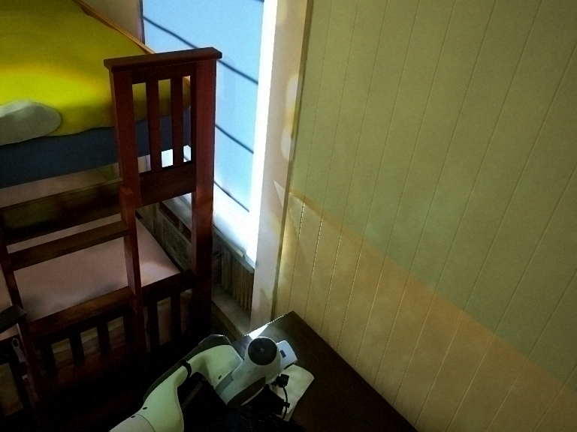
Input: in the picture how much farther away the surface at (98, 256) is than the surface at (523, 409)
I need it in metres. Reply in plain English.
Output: Relative to the surface at (523, 409), the surface at (98, 256) is further back by 1.06 m.
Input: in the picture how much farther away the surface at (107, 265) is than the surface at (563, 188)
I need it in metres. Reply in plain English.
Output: Relative to the surface at (563, 188), the surface at (107, 265) is further back by 1.24 m.
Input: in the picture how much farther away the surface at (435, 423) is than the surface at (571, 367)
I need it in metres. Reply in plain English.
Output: Relative to the surface at (571, 367), the surface at (435, 423) is further back by 0.37 m.
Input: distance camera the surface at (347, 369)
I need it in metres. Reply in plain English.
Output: The surface at (347, 369) appears at a camera distance of 1.58 m.
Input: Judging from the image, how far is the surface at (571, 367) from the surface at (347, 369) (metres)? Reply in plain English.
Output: The Euclidean distance from the surface at (571, 367) to the surface at (347, 369) measures 0.69 m.
